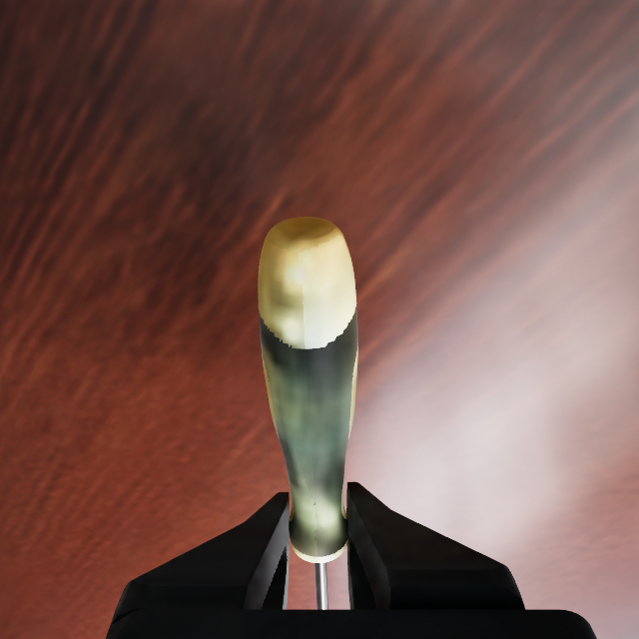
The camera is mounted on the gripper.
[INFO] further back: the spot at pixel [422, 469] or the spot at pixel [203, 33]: The spot at pixel [422, 469].
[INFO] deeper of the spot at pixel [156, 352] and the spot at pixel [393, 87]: The spot at pixel [156, 352].
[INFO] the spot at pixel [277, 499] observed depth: 17 cm.
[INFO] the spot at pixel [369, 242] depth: 19 cm.
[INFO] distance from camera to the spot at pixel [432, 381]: 22 cm.
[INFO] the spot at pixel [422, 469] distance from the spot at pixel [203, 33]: 16 cm.
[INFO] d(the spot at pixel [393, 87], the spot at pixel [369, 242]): 4 cm.
